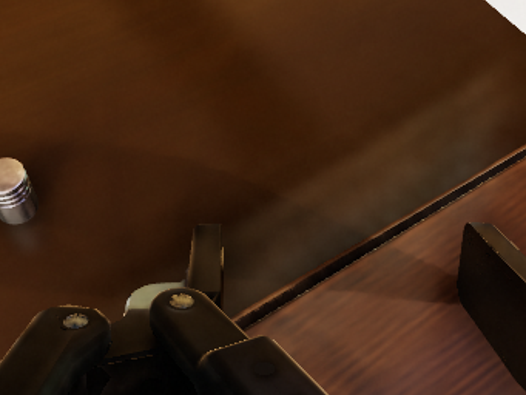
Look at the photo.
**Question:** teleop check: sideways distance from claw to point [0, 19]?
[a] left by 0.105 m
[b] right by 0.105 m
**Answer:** [a] left by 0.105 m

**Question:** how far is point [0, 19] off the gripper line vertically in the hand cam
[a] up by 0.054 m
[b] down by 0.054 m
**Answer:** [a] up by 0.054 m

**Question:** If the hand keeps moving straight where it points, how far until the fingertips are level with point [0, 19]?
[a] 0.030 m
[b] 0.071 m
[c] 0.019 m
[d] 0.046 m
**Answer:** [b] 0.071 m

